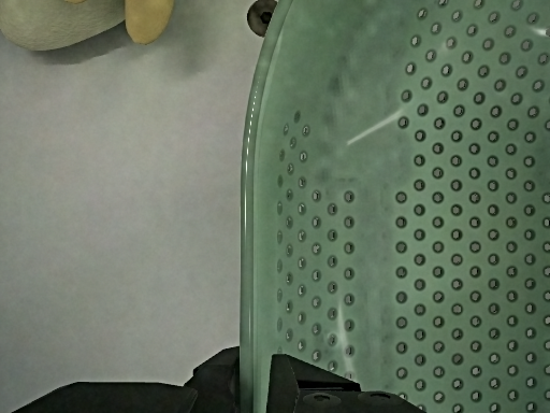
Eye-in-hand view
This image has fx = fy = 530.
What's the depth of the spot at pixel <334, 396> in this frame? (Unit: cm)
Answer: ~8.8 centimetres
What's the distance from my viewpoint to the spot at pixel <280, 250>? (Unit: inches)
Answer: ~6.6 inches
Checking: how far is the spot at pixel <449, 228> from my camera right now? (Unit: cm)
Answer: ~19.7 centimetres
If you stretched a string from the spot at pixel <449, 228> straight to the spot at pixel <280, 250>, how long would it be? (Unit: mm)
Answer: ~69 millimetres
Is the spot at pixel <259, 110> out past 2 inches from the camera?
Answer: yep
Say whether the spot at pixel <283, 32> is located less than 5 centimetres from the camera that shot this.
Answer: nope
